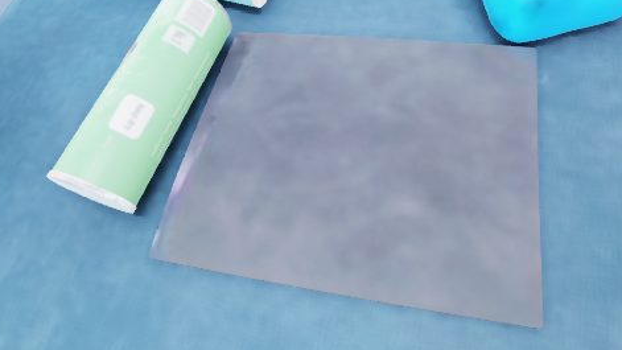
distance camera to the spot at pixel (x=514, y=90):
33.5 centimeters.
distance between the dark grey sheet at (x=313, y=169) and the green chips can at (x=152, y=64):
15.8 centimeters.
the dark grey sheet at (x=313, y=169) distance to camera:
32.9 centimeters.
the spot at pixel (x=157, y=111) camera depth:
31.4 centimeters.
